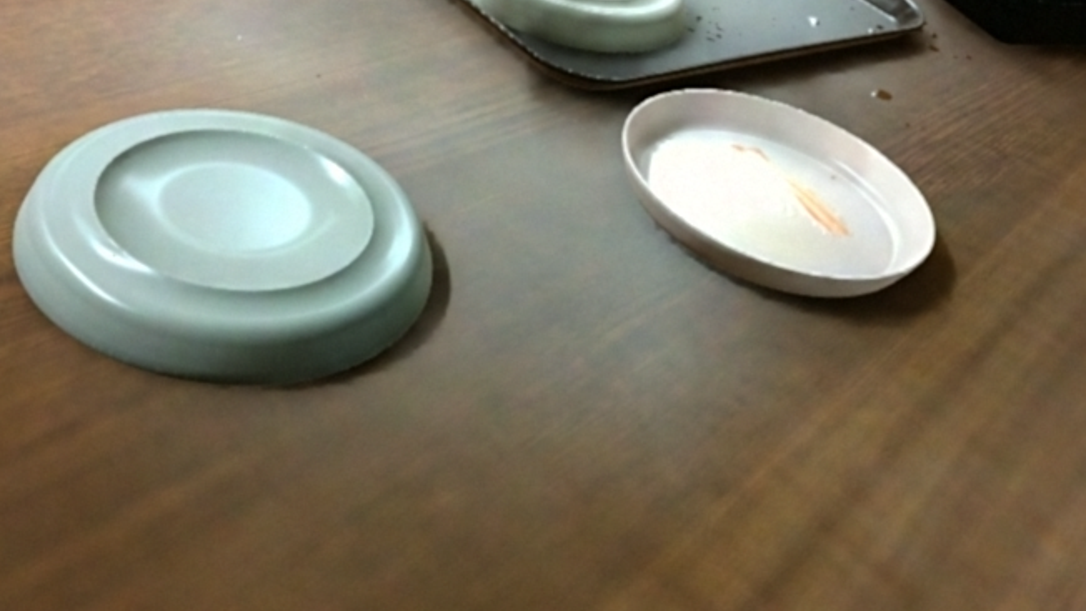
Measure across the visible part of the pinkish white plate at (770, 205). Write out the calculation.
Actual size ≈ 18.4 cm
Opposite edges: (623, 134), (925, 255)
Size in the image = √((925 - 623)² + (255 - 134)²) = 325 px
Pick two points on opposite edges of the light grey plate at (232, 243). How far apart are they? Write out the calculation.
Actual size ≈ 17.5 cm
Opposite edges: (13, 248), (429, 248)
Size in the image = 429 - 13 = 416 px
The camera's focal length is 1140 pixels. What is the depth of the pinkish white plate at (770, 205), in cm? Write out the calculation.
Depth = focal length · actual size / size in the image = 1140 · 18.4 / 325 = 64.5 cm
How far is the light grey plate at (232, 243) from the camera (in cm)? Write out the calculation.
Depth = focal length · actual size / size in the image = 1140 · 17.5 / 416 = 48.0 cm
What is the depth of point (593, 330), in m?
0.538
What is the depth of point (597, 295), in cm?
55.9
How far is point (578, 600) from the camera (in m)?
0.415
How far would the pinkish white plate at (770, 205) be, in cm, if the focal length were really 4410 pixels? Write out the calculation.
Depth = focal length · actual size / size in the image = 4410 · 18.4 / 325 = 249.7 cm
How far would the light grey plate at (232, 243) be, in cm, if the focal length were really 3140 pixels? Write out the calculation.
Depth = focal length · actual size / size in the image = 3140 · 17.5 / 416 = 132.1 cm
